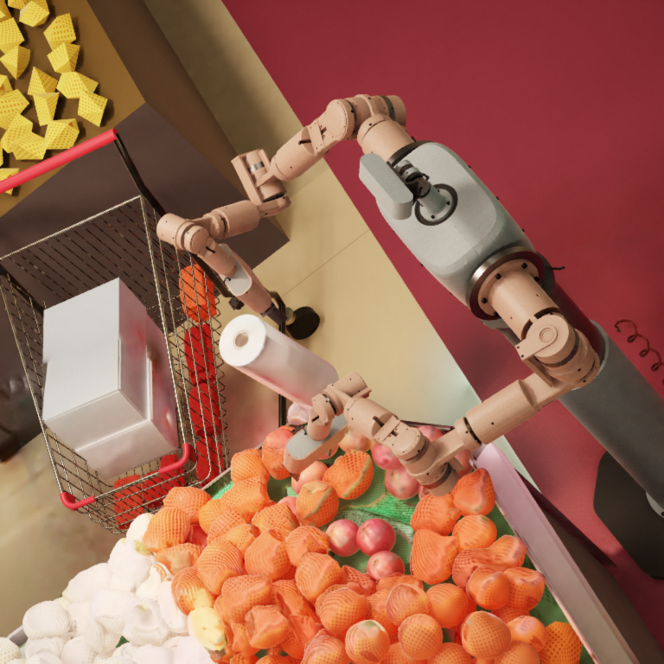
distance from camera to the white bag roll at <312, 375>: 4.4 m.
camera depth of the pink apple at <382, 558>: 4.3 m.
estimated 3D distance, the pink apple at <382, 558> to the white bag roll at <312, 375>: 0.4 m.
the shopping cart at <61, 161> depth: 5.3 m.
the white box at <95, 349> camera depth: 5.3 m.
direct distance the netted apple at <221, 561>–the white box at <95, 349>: 1.1 m.
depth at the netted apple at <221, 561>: 4.3 m.
